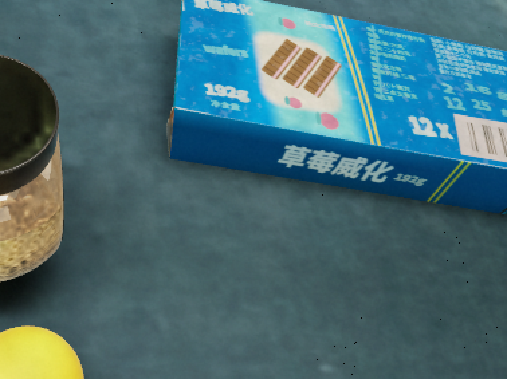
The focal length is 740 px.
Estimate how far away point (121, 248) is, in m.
0.39
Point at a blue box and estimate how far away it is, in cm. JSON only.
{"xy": [254, 95], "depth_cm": 40.6}
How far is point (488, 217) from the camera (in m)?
0.44
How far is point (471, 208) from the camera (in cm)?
44.0
